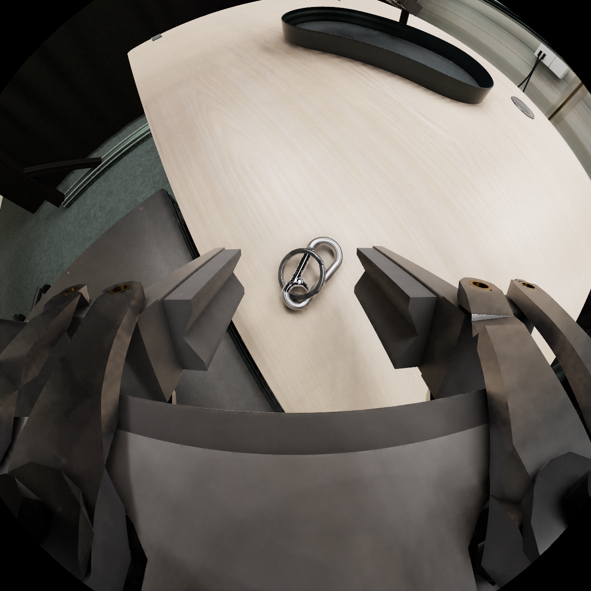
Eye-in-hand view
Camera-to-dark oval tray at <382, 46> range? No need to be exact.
The camera is 20 centimetres from the dark oval tray at <382, 46>.
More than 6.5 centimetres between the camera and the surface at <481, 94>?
Yep
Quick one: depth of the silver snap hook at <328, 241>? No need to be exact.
14 centimetres from the camera.
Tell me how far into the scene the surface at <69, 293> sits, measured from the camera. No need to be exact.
Depth: 4 centimetres.
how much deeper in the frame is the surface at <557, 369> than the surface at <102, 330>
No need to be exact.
Around 64 centimetres, I think.
